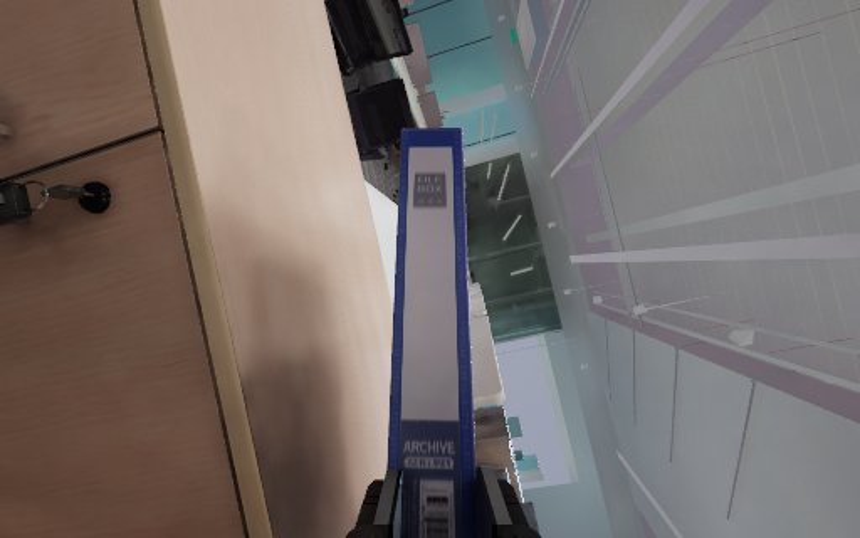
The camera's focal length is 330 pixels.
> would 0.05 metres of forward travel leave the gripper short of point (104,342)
Yep.
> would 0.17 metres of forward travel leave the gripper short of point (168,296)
Nope.
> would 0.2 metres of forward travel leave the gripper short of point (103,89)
Nope.
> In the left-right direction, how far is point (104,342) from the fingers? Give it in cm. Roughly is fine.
About 24 centimetres left.
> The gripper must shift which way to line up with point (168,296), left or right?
Pretty sure it's left.
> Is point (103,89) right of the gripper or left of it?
Left for point (103,89).
